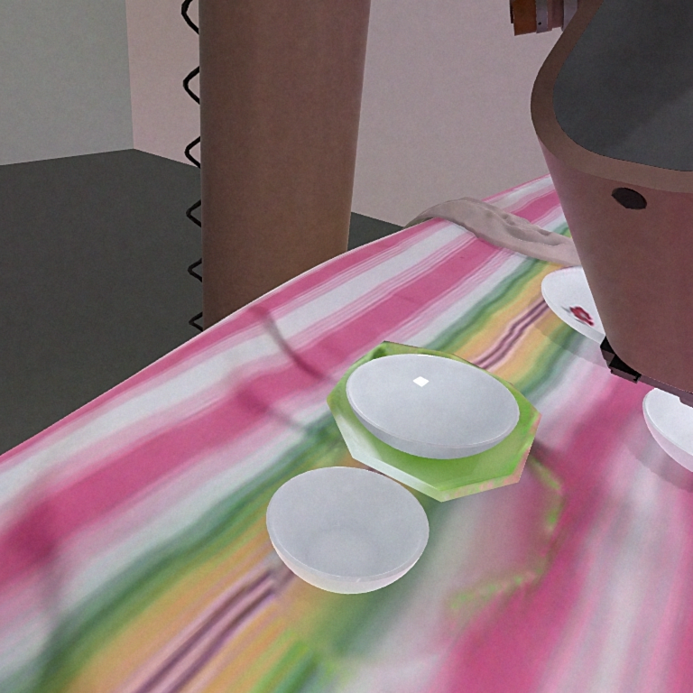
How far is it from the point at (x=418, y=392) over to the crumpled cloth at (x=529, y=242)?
28.2 cm
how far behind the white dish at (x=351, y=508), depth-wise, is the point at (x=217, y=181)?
45.1 cm
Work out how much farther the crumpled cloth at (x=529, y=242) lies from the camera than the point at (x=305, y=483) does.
31.0 cm
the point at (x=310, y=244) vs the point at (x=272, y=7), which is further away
the point at (x=310, y=244)
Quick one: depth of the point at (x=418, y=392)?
32.3 cm
